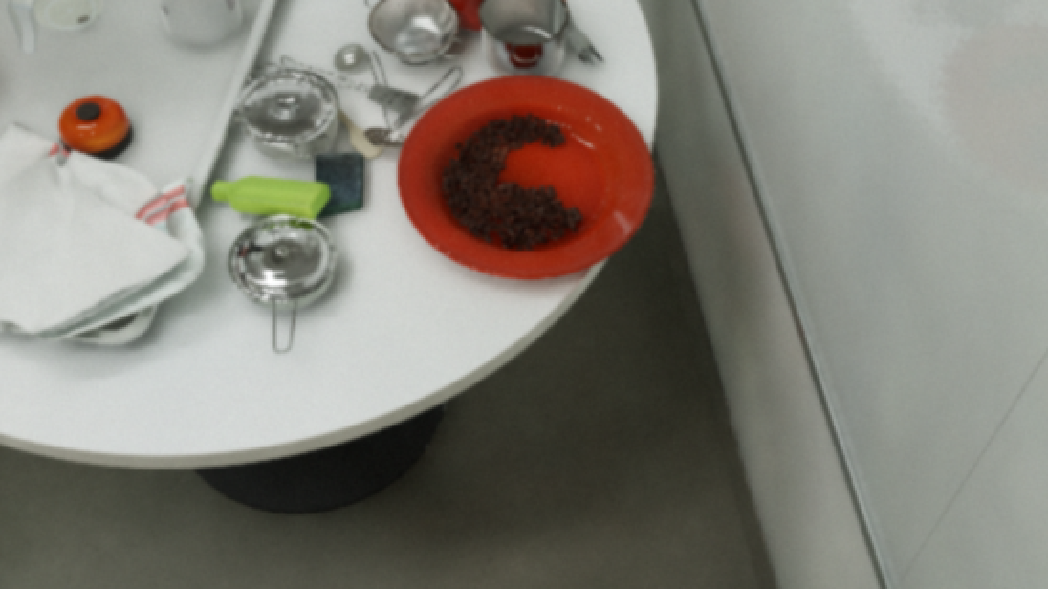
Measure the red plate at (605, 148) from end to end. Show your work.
Physical span ≈ 25.9 cm
Endpoints: (397, 176), (653, 176)
Span in the image = 653 − 397 = 256 px
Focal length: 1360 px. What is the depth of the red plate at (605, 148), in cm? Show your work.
Distance from the camera = focal length × physical span / span in the image = 1360 × 25.9 / 256 = 137.6 cm
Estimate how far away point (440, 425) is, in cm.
202.9
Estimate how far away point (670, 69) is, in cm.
206.7
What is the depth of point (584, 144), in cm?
144.2
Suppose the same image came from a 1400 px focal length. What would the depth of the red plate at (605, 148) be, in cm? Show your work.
Distance from the camera = focal length × physical span / span in the image = 1400 × 25.9 / 256 = 141.6 cm
